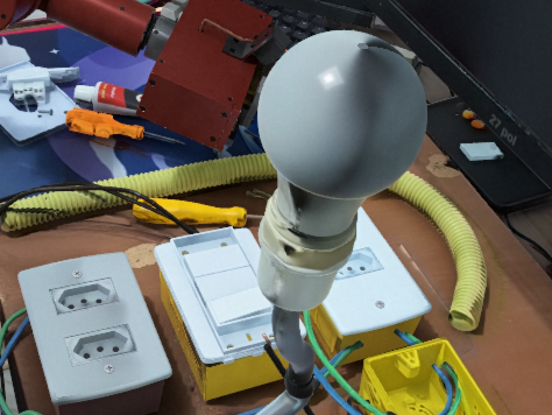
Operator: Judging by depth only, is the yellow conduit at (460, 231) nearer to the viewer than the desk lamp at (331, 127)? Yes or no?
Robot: No
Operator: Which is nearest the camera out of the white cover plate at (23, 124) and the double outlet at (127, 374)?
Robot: The double outlet
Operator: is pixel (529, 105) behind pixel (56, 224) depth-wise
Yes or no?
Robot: No
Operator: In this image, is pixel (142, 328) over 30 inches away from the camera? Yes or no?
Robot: No
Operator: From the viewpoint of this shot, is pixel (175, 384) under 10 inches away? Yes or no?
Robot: No
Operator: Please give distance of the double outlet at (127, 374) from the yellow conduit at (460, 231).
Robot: 12.8 inches
